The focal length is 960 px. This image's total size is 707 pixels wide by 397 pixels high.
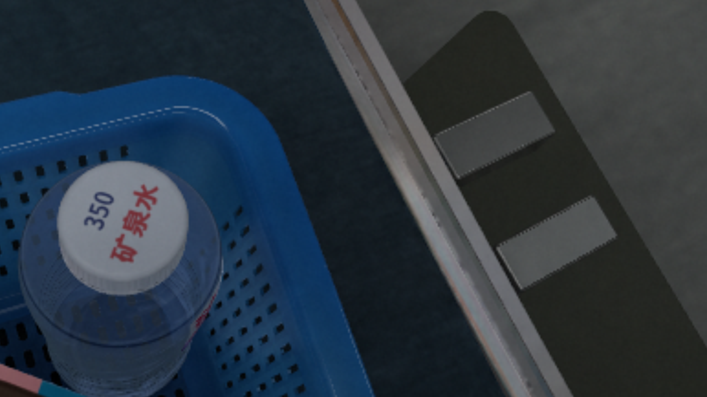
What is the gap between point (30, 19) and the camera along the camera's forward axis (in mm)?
457

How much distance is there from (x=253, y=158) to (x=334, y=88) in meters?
0.14

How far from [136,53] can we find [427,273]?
6.90 inches

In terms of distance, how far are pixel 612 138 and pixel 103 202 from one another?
1.22 meters

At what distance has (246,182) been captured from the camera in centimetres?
34.6

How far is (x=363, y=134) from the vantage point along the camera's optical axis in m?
0.48

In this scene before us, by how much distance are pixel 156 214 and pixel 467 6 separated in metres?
1.20

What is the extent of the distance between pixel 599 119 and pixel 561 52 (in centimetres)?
11.8

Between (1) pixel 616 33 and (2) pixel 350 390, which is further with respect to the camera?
(1) pixel 616 33

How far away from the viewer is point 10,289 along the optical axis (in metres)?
0.41

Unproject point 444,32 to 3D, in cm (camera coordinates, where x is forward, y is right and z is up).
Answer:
(137.6, 13.2, 24.2)

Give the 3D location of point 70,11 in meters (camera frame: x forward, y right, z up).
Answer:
(0.463, -0.135, 0.089)

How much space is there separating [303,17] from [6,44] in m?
0.14

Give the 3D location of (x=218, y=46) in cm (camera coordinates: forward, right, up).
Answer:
(47.4, -6.6, 7.5)

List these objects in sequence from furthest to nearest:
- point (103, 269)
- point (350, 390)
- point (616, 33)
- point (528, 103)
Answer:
point (616, 33)
point (528, 103)
point (350, 390)
point (103, 269)

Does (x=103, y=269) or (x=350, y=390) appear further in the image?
(x=350, y=390)

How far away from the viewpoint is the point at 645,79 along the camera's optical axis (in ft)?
4.70

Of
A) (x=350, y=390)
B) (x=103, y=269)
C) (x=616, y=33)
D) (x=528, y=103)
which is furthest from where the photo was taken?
(x=616, y=33)

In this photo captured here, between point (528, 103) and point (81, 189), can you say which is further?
point (528, 103)

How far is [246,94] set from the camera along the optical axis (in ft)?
1.54

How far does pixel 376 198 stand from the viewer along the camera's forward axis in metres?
0.47

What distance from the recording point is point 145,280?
251mm

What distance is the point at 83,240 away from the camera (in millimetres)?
246
